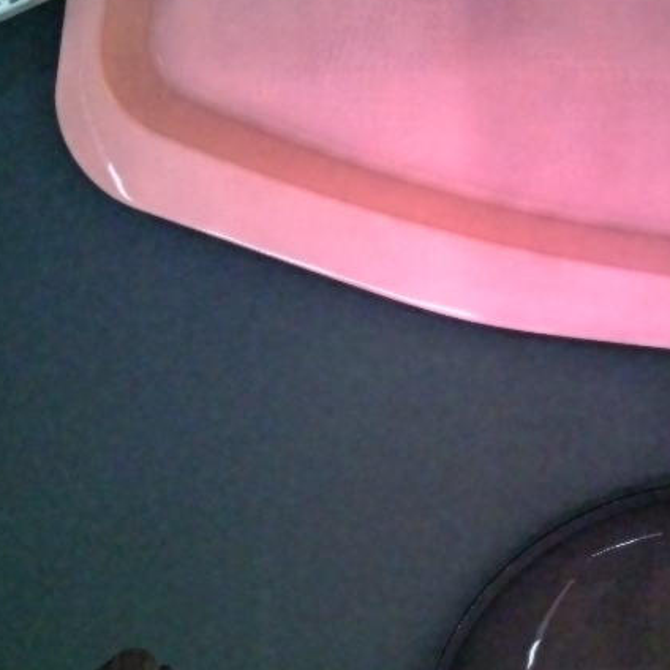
Question: Robot self-check: advance 210 mm in gripper direction; still short of the spot at (326, 424)? Return a boolean.
Answer: false

Question: What distance separates the spot at (490, 259) from the camera? Report lengths in mm. Digits only.
Answer: 247

Question: how much do i slide the jaws over and up or down so they're lined up on the spot at (490, 259)
Report lengths in mm. Digits only. Use signs: + is right and down.
Answer: 6, -6

Question: Relative to the hand, does the spot at (326, 424) fall on the left or right?
Answer: left

